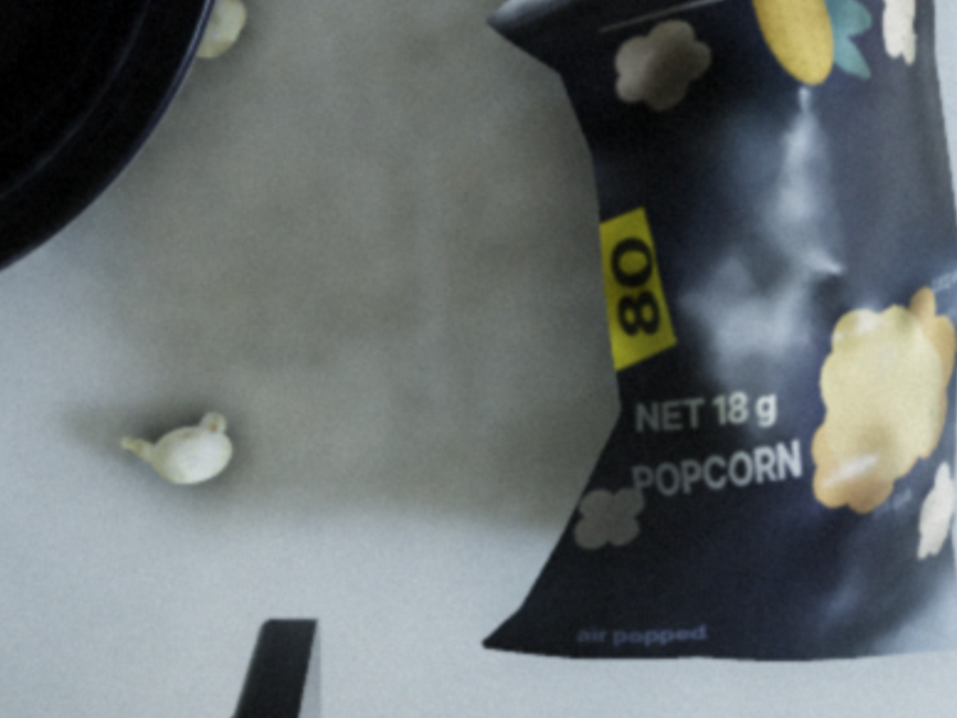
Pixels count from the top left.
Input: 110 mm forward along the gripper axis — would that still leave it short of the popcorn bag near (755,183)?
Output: no
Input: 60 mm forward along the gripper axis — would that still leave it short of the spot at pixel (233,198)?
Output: yes
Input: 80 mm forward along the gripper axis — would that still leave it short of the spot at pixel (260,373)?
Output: yes
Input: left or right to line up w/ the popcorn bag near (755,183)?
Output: My answer: right.
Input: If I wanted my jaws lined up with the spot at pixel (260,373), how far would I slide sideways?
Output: 6.7 cm to the left, approximately.
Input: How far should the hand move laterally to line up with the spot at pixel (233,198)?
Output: From here, 7.3 cm to the left.
